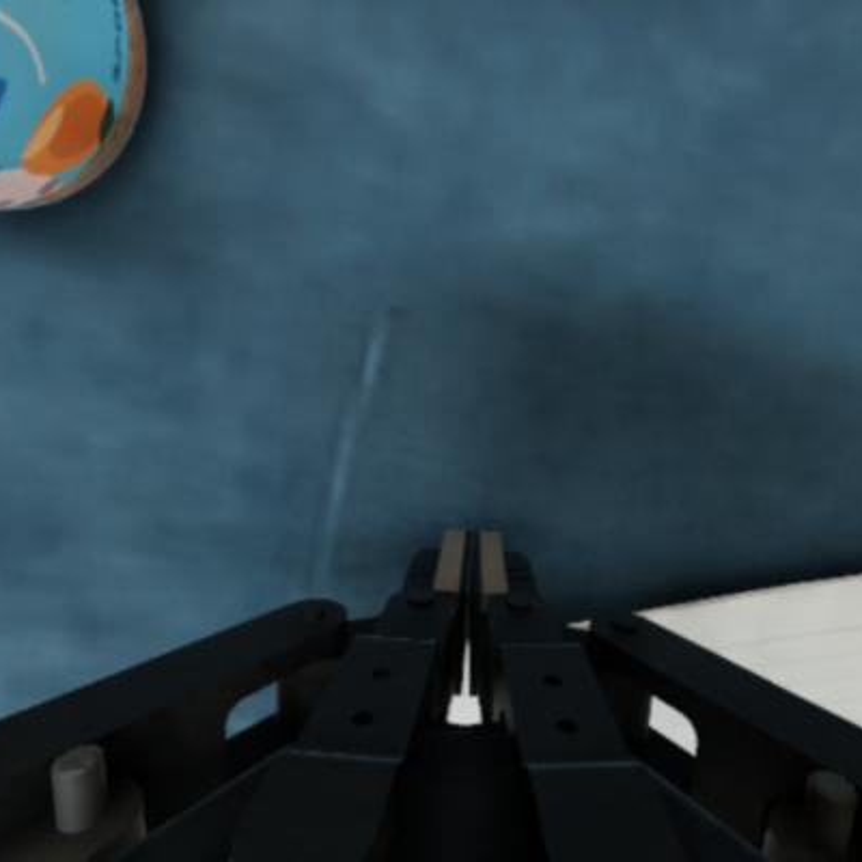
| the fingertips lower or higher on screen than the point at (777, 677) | higher |
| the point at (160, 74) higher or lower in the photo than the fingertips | higher |
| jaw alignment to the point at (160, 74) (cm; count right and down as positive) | -7, -11 |
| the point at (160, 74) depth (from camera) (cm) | 13 |
